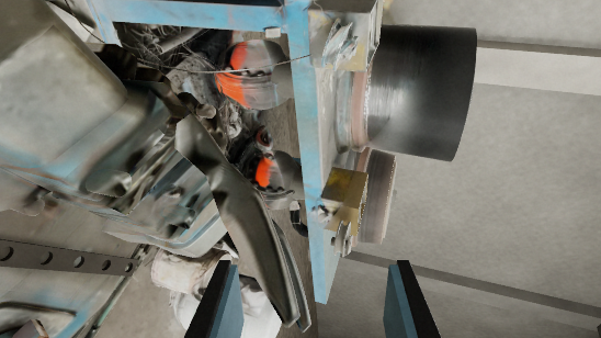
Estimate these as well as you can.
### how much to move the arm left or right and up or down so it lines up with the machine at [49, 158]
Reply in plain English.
Pointing the fingers straight at the machine at [49, 158] calls for a shift of 14.6 cm left and 1.5 cm up.

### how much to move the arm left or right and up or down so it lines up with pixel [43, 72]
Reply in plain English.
Pointing the fingers straight at pixel [43, 72] calls for a shift of 12.8 cm left and 6.4 cm up.

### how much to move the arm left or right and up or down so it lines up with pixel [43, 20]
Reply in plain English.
Pointing the fingers straight at pixel [43, 20] calls for a shift of 12.5 cm left and 8.7 cm up.

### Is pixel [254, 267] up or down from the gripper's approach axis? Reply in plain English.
To aim directly at pixel [254, 267], the end effector must shift, in its own frame, down.

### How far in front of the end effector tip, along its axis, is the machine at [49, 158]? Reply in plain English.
Along the tool axis, the machine at [49, 158] sits beyond the tool tip by 7.7 cm.

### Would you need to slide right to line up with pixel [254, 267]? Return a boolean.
false

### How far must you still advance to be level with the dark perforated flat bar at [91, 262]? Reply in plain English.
Along the gripper's pointing direction, the dark perforated flat bar at [91, 262] lies ahead of the fingertips by 17.5 cm.

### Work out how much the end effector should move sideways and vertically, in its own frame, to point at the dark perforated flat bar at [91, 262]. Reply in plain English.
In the tool frame, pointing the fingers straight at the dark perforated flat bar at [91, 262] calls for a shift of 22.5 cm left and 15.2 cm down.

